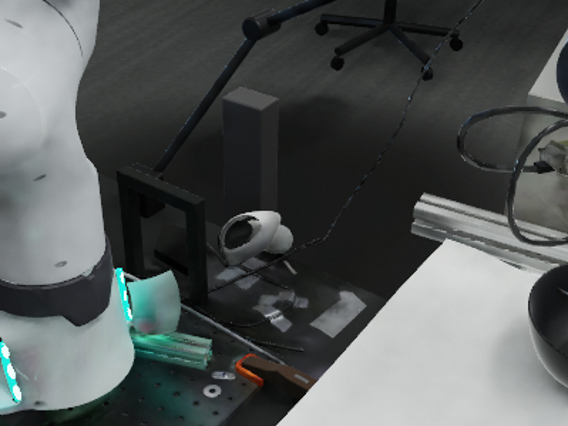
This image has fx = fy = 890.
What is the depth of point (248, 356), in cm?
98.5
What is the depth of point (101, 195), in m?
1.264
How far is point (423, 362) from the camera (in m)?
0.900
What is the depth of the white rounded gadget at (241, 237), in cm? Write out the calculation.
Actual size: about 9.1 cm
Endpoints: (217, 244), (285, 227)
Apparent size = sqrt((285 - 217)^2 + (244 - 227)^2) = 70 px
Depth = focal length * actual size / apparent size = 890 * 9.1 / 70 = 115.7 cm
